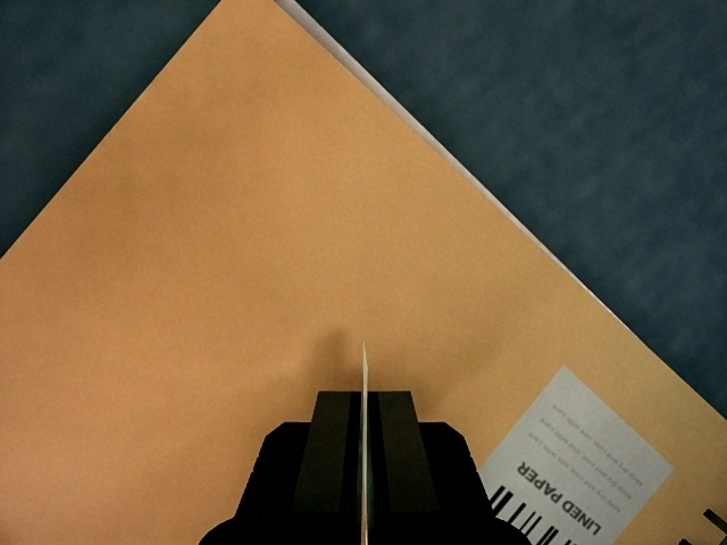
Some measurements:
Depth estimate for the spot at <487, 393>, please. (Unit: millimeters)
about 120 millimeters

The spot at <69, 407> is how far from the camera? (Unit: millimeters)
about 103 millimeters

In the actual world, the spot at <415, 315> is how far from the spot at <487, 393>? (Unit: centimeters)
about 2.2 centimeters

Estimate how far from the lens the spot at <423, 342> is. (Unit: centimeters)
about 11.5 centimeters

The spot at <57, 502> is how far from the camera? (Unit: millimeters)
about 105 millimeters

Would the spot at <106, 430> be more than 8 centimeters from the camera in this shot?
yes

